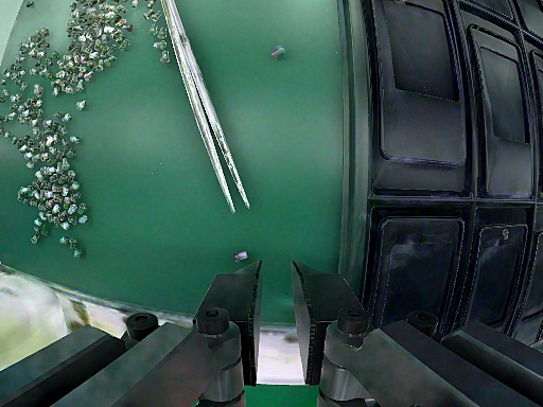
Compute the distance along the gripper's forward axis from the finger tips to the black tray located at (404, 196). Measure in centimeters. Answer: About 1.0cm, forward only.
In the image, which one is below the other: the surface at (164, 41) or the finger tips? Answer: In the image, the finger tips are below the surface at (164, 41).
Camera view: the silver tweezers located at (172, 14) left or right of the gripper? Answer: The silver tweezers located at (172, 14)? left.
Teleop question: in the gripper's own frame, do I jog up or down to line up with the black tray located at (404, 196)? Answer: Go up.
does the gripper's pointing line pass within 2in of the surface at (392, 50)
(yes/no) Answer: no
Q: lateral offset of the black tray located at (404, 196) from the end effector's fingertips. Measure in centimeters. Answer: It comes to 6.3cm to the right.
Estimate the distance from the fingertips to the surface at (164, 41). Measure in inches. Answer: 5.0in from the fingertips.
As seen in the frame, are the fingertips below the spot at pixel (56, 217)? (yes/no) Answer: Yes.
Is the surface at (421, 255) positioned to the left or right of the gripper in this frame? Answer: Right, I think.
